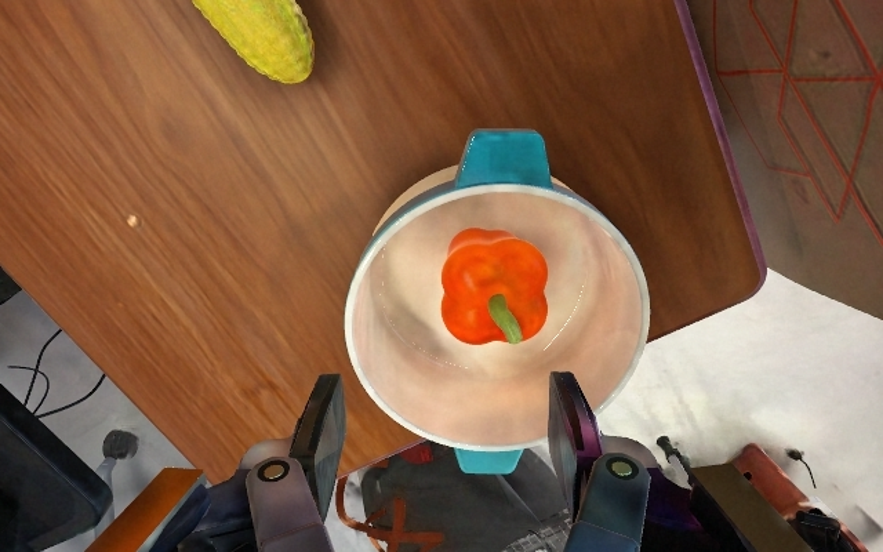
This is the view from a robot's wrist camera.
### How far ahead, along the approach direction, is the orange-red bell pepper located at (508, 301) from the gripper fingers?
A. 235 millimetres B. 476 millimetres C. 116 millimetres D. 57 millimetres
D

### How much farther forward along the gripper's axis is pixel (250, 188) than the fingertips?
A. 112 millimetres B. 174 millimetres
A

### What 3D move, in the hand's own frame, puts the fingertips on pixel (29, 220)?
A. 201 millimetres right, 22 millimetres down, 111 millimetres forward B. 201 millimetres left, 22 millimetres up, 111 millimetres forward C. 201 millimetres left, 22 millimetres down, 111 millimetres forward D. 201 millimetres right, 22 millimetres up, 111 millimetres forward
B

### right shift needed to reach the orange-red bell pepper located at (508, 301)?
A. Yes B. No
A

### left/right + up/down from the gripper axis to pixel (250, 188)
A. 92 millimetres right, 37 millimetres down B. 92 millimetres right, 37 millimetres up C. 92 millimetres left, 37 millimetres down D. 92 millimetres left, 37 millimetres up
D

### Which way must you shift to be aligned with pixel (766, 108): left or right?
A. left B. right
B

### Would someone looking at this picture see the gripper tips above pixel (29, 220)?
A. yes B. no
B

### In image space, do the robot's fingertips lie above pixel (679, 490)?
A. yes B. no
A

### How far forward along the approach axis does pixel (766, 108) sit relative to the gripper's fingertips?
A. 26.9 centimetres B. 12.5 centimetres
B

